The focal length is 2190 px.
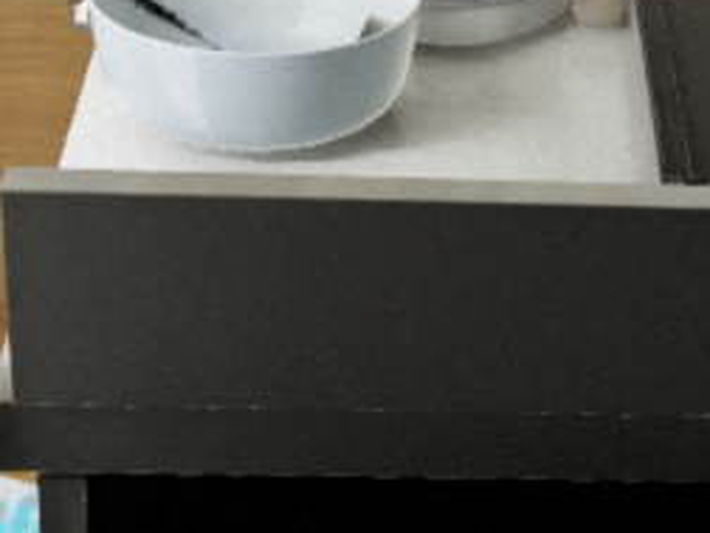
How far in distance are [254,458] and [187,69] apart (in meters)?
0.243

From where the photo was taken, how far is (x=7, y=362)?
988 millimetres

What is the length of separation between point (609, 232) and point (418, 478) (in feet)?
0.494

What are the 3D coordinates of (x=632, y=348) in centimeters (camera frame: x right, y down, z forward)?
(11.9, 3.5, 94.0)

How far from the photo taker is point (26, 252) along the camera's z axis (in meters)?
0.923

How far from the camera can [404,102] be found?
123.3 cm

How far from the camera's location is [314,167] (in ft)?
3.806

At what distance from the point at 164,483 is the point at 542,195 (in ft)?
0.709

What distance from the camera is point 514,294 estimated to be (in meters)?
0.928

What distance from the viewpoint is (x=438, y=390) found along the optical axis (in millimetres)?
952

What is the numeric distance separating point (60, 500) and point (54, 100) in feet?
7.906

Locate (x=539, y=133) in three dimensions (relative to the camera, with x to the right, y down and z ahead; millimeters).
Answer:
(101, -73, 1201)

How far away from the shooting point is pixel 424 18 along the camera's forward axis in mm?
1286

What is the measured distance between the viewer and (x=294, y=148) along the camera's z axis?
3.829 feet
